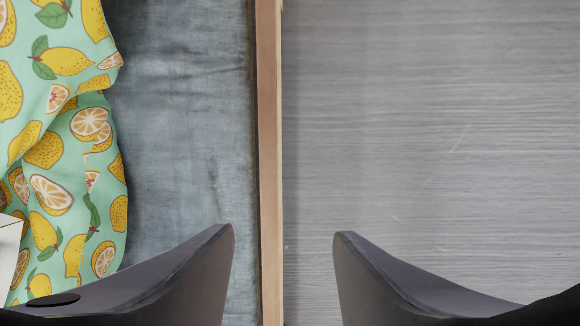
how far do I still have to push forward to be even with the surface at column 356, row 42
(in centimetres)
Still 19.0 cm.

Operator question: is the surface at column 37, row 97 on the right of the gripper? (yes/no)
No.

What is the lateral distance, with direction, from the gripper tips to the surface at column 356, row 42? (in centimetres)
Estimate: 5.2 cm right.

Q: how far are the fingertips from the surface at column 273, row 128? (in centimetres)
Looks like 7.2 cm.

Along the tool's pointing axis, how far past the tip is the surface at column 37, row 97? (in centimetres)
6.7 cm along the approach axis.

